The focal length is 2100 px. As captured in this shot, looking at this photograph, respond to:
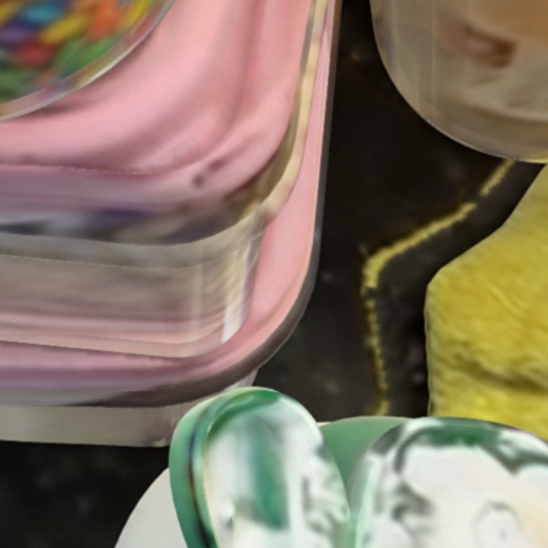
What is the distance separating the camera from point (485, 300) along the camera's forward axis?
1.667ft

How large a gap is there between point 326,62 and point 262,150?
121 mm

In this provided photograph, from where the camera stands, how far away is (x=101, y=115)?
35.4 centimetres

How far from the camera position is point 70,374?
1.402 feet

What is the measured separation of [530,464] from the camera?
0.234 meters

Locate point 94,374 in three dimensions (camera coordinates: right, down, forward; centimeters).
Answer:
(-3.6, 2.0, 42.7)

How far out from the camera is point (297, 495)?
0.232m

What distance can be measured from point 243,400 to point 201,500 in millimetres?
17

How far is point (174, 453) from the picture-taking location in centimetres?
21.2

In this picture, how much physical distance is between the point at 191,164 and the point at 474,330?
0.584 feet

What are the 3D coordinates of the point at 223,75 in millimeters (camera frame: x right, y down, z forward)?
(-8, -34, 356)

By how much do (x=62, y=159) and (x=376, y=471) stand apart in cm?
13.2

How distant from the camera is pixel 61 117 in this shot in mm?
354

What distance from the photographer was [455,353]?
0.504m

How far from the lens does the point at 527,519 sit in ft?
0.755

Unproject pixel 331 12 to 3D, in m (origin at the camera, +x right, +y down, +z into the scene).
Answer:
(0.013, -0.058, 0.465)
